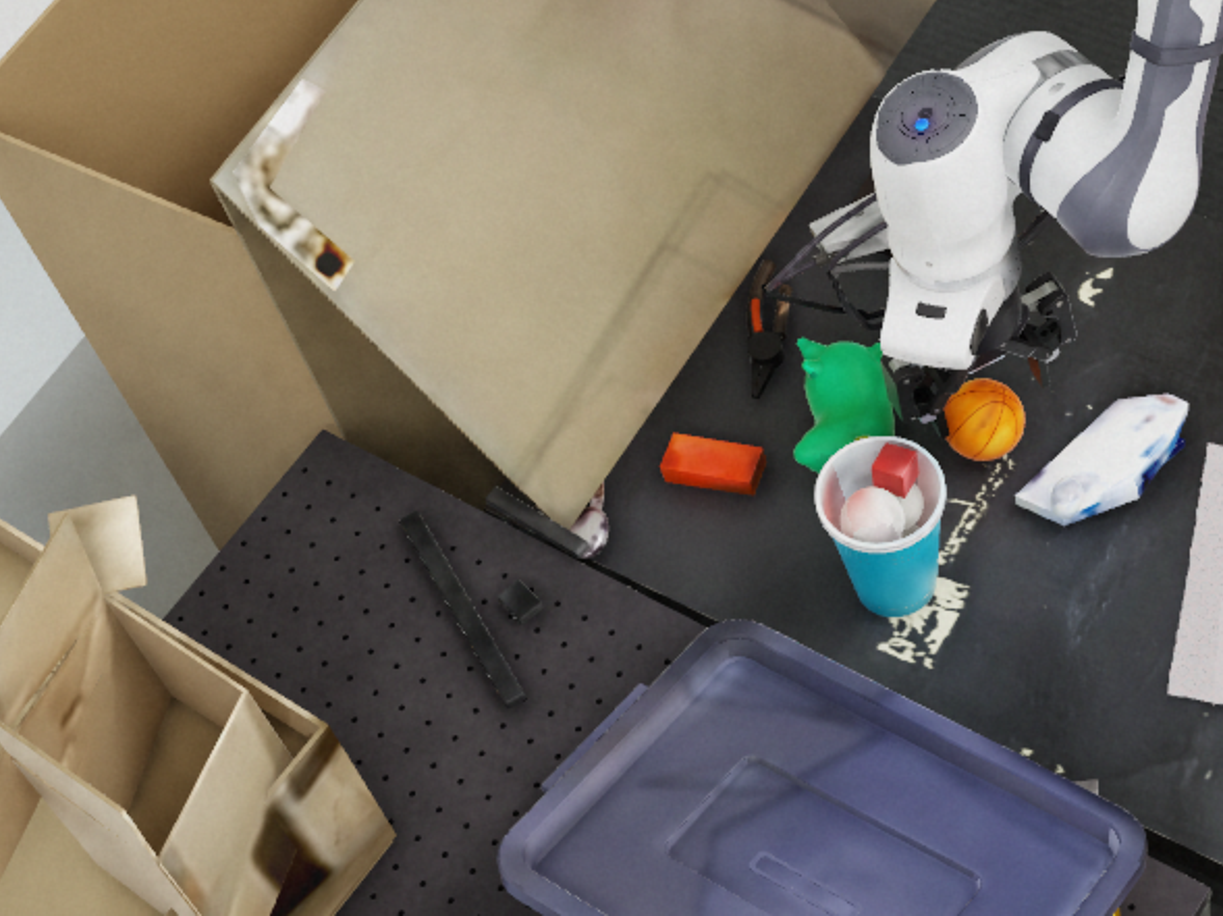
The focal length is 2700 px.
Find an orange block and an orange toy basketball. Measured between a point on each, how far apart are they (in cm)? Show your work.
Orange block: pixel (680, 466), depth ≈ 209.4 cm
Orange toy basketball: pixel (991, 412), depth ≈ 202.1 cm
Offset in the image plane ≈ 23.7 cm
Depth offset = 209.4 - 202.1 = 7.3 cm
Total distance = √(offset in the image plane² + depth offset²) = √(23.7² + 7.3²) = 24.8 cm
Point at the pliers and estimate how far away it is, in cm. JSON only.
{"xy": [771, 352], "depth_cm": 214.9}
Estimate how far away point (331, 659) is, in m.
1.98
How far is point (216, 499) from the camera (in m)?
2.47
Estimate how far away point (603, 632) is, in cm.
195.0
